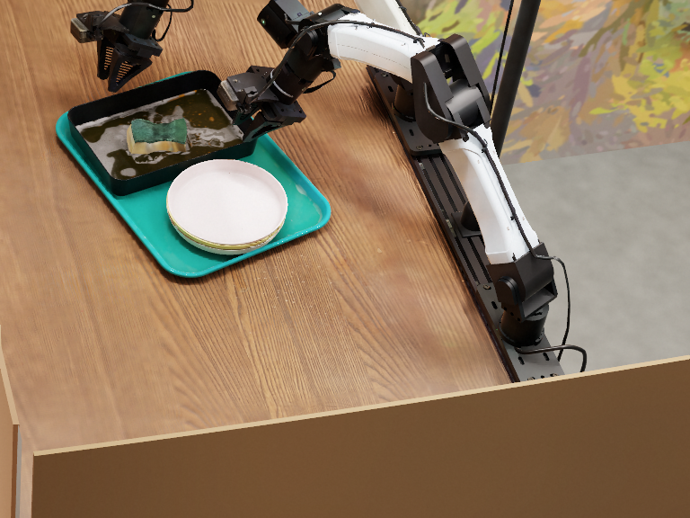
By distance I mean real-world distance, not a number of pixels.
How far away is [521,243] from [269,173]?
46.2 centimetres

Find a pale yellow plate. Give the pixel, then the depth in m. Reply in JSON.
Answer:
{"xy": [207, 243], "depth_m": 2.575}

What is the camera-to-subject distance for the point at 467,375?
8.228 feet

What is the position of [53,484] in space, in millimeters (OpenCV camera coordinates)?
(-258, 199, 1516)

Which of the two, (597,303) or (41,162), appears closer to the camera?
(41,162)

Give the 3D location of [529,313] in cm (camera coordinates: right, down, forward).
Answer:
(26.5, 7.8, 246.1)

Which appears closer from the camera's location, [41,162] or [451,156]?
[451,156]

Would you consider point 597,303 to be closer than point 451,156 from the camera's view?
No

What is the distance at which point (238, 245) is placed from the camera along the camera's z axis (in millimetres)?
2579

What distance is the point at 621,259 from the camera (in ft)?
12.379

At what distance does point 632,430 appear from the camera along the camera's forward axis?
172.9 cm

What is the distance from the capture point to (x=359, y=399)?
244.9cm

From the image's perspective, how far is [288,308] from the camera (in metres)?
2.553

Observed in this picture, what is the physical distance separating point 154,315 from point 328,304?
26.2 centimetres

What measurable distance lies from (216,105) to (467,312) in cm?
56.9

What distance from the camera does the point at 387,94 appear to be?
9.407 feet

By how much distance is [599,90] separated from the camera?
3.854 meters

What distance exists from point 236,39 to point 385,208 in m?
0.461
